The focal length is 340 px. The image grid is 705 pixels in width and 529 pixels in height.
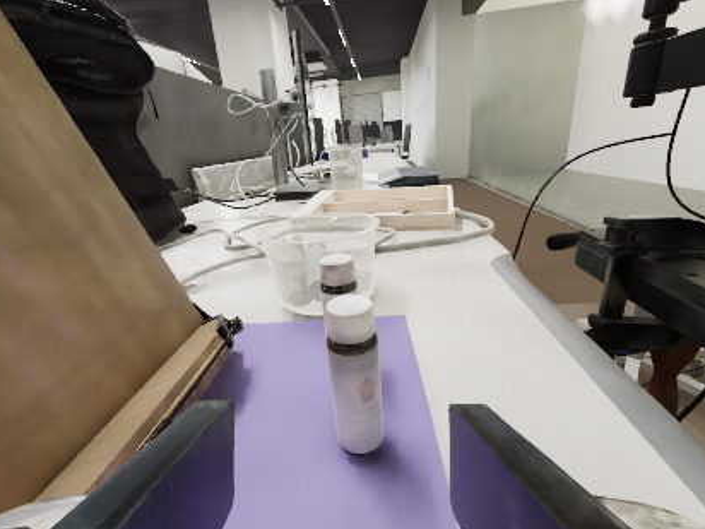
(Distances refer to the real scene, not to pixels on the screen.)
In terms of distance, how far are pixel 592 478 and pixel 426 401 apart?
0.078 meters

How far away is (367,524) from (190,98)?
50.90 inches

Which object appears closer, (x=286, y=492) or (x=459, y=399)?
(x=286, y=492)

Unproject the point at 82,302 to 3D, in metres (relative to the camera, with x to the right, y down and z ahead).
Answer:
(-0.142, 0.020, 0.169)

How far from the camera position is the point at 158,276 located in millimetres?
224

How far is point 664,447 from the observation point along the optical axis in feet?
0.544

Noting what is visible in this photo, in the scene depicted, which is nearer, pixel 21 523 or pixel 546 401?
pixel 21 523

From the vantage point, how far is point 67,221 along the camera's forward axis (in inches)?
6.97

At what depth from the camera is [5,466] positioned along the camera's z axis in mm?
120

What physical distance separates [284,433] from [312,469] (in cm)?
2.8

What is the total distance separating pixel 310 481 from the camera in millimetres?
155

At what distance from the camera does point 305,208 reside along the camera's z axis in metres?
0.647

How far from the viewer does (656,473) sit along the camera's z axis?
15.3cm

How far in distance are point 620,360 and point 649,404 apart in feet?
4.035

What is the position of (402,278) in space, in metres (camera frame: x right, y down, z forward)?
(0.052, 0.015, 0.377)

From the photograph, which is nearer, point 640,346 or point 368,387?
point 368,387

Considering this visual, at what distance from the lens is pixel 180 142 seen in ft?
3.398
